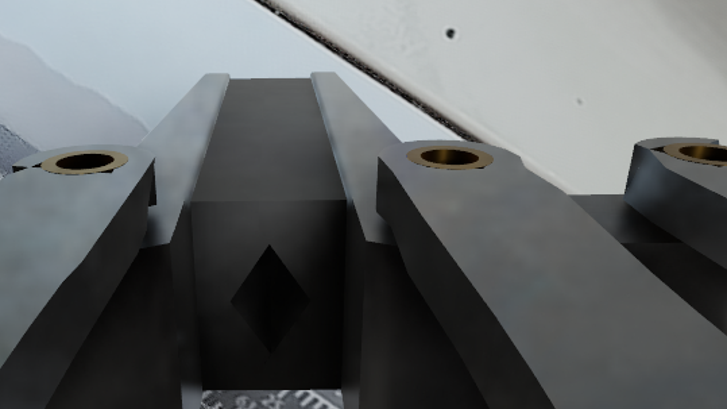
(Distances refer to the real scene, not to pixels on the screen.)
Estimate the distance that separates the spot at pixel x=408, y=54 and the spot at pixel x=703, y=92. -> 9.9 centimeters
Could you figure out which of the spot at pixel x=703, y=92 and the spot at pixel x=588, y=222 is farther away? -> the spot at pixel x=703, y=92
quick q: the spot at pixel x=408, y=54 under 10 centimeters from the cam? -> no
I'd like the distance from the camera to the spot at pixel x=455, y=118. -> 22.6 centimeters
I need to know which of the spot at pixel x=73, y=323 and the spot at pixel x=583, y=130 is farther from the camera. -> the spot at pixel x=583, y=130
